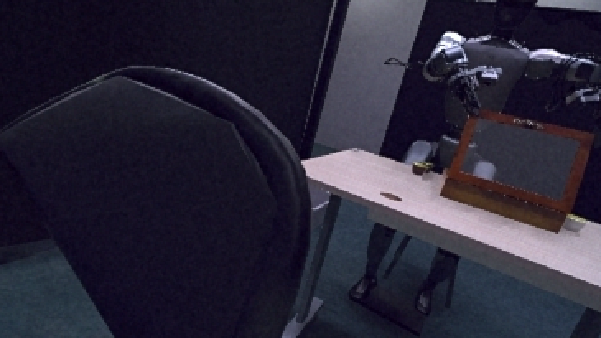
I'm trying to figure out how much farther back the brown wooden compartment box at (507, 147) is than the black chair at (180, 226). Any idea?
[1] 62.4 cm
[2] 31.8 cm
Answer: [1]
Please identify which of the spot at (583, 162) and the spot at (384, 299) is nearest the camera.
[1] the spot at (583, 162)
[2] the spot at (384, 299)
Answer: [1]
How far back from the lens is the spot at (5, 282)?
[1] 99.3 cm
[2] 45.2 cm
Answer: [1]
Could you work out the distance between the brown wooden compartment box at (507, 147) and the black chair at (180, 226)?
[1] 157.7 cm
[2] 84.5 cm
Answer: [2]
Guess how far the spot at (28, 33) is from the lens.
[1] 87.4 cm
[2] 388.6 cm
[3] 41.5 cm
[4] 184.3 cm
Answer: [1]
